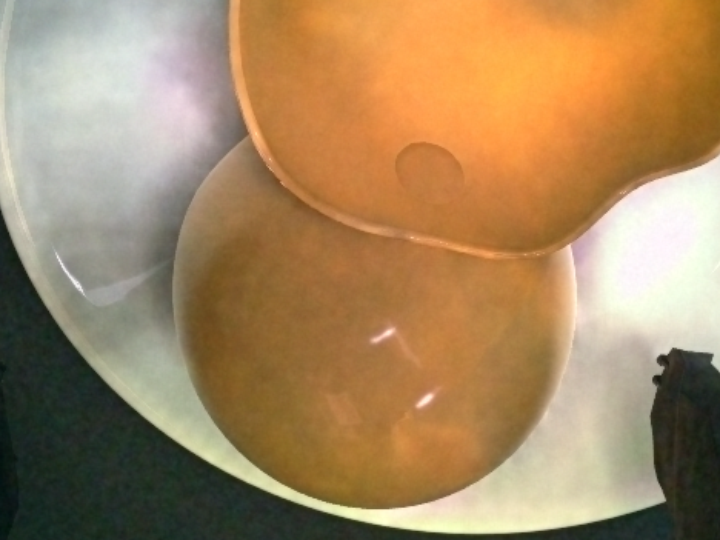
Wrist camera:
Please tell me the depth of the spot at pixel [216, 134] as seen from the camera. It's roughly 148 mm from the lens.
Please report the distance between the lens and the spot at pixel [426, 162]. The spot at pixel [426, 162] sits about 129 mm away.
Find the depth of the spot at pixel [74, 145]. 143 mm from the camera.
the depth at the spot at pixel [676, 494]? Estimated at 135 mm.
